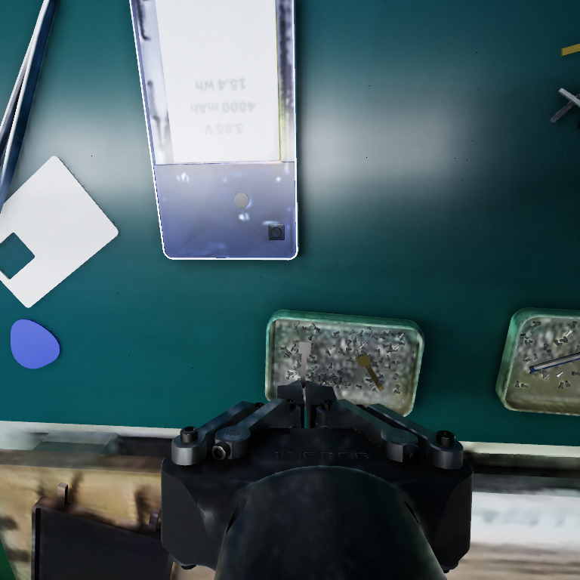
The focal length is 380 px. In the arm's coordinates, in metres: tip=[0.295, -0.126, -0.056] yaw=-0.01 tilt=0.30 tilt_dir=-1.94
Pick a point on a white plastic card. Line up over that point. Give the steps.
White plastic card: at (60, 240)
Where the gripper would land: (303, 374)
Error right in the picture: about -0.151 m
Error up in the picture: about 0.079 m
Picture right, in the arm's axes = (cos(yaw), sin(yaw)) = (cos(-0.01), sin(-0.01)) = (1.000, -0.010)
Picture up, in the arm's axes = (-sin(yaw), cos(yaw)) = (0.010, 1.000)
Move = error right * picture right + error up * picture up = -0.151 * (1.000, -0.010) + 0.079 * (0.010, 1.000) = (-0.150, 0.081) m
New position = tip + move = (0.295, -0.126) + (-0.150, 0.081) = (0.145, -0.045) m
Length of the move = sqrt((-0.150)^2 + 0.081^2) = 0.170 m
Lined up already (within 0.02 m)? 0.170 >= 0.02, so no
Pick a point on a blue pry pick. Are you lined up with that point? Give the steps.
Blue pry pick: at (38, 350)
Where the gripper would land: (303, 374)
Error right in the picture: about -0.181 m
Error up in the picture: about 0.002 m
Picture right, in the arm's axes = (cos(yaw), sin(yaw)) = (cos(-0.01), sin(-0.01)) = (1.000, -0.010)
Picture up, in the arm's axes = (-sin(yaw), cos(yaw)) = (0.010, 1.000)
Move = error right * picture right + error up * picture up = -0.181 * (1.000, -0.010) + 0.002 * (0.010, 1.000) = (-0.181, 0.004) m
New position = tip + move = (0.295, -0.126) + (-0.181, 0.004) = (0.114, -0.122) m
Length of the move = sqrt((-0.181)^2 + 0.004^2) = 0.181 m
Lined up (within 0.02 m)? 0.181 >= 0.02, so no
